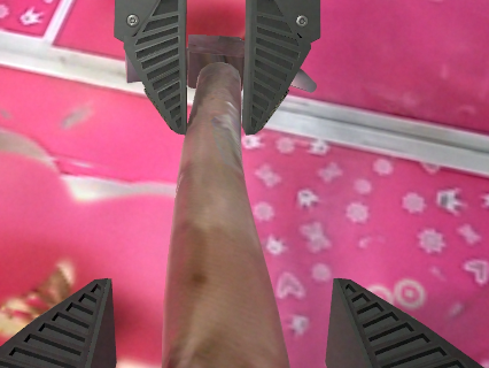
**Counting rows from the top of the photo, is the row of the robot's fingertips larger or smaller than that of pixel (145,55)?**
Larger

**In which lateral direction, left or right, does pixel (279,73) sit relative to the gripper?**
Right

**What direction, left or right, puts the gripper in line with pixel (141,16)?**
Left

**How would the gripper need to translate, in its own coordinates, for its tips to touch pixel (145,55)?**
Left: 2.8 cm, up: 4.5 cm, forward: 11.7 cm

